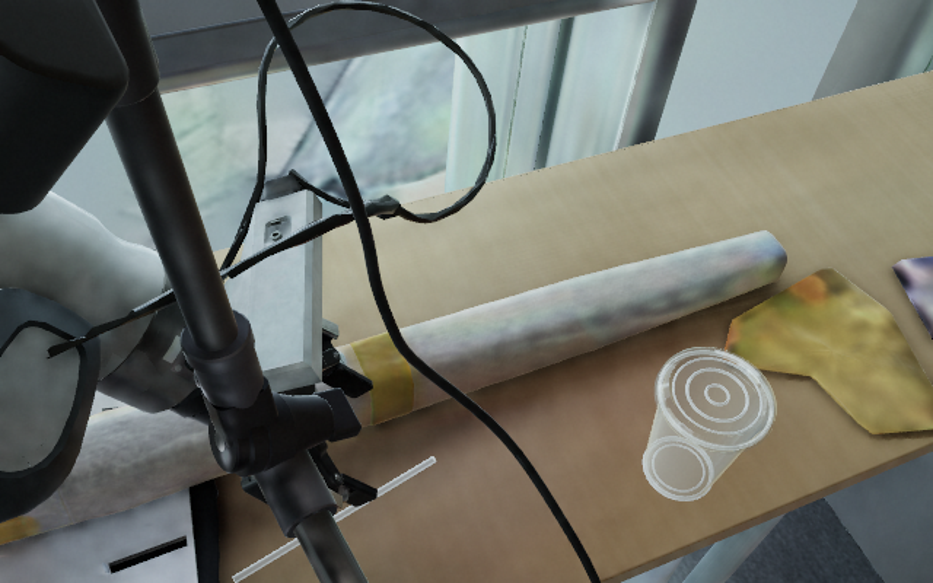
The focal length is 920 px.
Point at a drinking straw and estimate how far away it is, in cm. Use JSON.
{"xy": [274, 554], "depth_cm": 73.5}
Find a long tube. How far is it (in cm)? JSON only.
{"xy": [541, 333], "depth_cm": 84.7}
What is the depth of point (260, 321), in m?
0.517
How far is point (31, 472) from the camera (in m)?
0.433
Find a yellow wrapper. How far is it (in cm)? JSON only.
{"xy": [843, 324], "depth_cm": 92.9}
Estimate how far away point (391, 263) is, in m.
0.947
